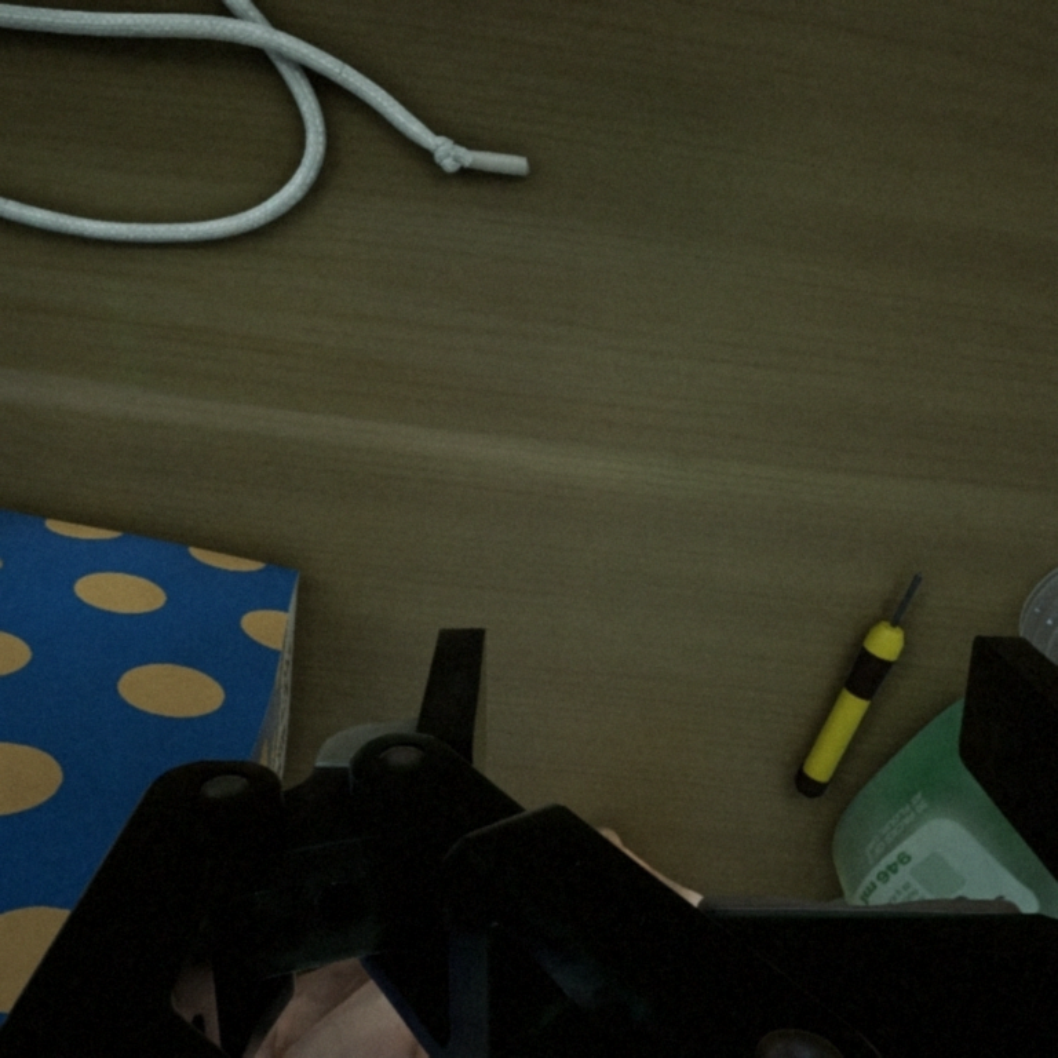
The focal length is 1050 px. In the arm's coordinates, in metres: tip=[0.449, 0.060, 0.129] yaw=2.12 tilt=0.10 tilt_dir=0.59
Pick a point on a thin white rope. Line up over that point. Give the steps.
Thin white rope: at (64, 22)
Where the gripper would land: (612, 358)
Error right in the image ~ -0.171 m
Error up in the image ~ 0.102 m
Image right, in the arm's axes = (cos(yaw), sin(yaw)) = (cos(2.12), sin(2.12)) = (-0.522, 0.853)
Image up, in the arm's axes = (-sin(yaw), cos(yaw)) = (-0.853, -0.522)
Move = error right * image right + error up * image up = -0.171 * (-0.522, 0.853) + 0.102 * (-0.853, -0.522) = (0.002, -0.199) m
Goal = tip + move = (0.449, 0.060) + (0.002, -0.199) = (0.451, -0.139) m
Length of the move = sqrt(0.002**2 + (-0.199)**2) = 0.199 m
Already lined up (within 0.02 m)? 0.199 >= 0.02, so no
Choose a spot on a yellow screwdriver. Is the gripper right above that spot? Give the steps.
Yellow screwdriver: at (875, 668)
Where the gripper would land: (612, 358)
Error right in the image ~ 0.104 m
Error up in the image ~ -0.117 m
Image right, in the arm's axes = (cos(yaw), sin(yaw)) = (cos(2.12), sin(2.12)) = (-0.522, 0.853)
Image up, in the arm's axes = (-sin(yaw), cos(yaw)) = (-0.853, -0.522)
Move = error right * image right + error up * image up = 0.104 * (-0.522, 0.853) + (-0.117) * (-0.853, -0.522) = (0.046, 0.150) m
Goal = tip + move = (0.449, 0.060) + (0.046, 0.150) = (0.495, 0.210) m
Length of the move = sqrt(0.046**2 + 0.150**2) = 0.157 m
Lined up (within 0.02 m)? 0.157 >= 0.02, so no
